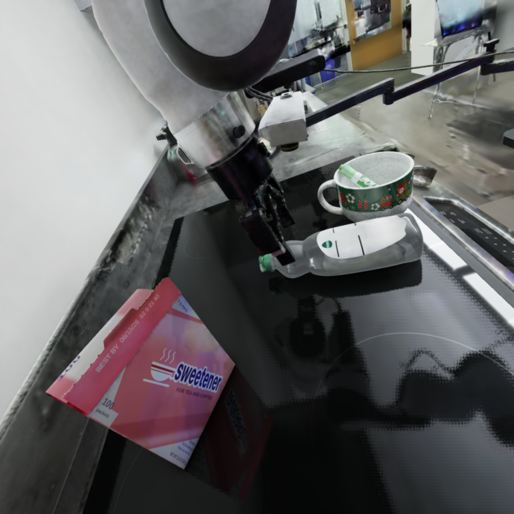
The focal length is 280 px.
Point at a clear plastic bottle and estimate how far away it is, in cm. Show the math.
Pixel: (357, 255)
Edges: (271, 264), (422, 234)
Apparent span = √((422 - 271)² + (264 - 234)²) = 154 px
Real span ≈ 21.5 cm
Depth = focal length × real span / apparent span = 280 × 21.5 / 154 = 39.1 cm
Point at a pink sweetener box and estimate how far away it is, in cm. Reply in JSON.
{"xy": [156, 385], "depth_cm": 26.3}
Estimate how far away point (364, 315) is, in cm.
36.4
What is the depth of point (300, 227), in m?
0.560
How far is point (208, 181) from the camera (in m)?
0.951
